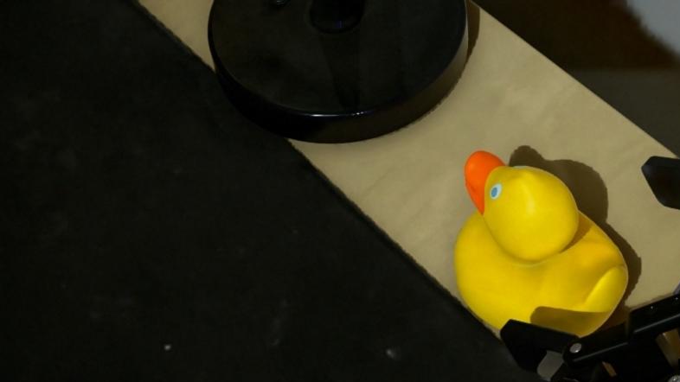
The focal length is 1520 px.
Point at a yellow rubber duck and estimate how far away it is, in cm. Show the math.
Pixel: (503, 255)
Opposite edges: (457, 236), (622, 256)
Apparent size = sqrt((622 - 457)**2 + (256 - 236)**2) = 166 px
True size ~ 6.8 cm
Depth = focal length * true size / apparent size = 1520 * 6.8 / 166 = 62.3 cm
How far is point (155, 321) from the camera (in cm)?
63.9
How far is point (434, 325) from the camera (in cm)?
62.9
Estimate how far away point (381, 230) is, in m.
0.66
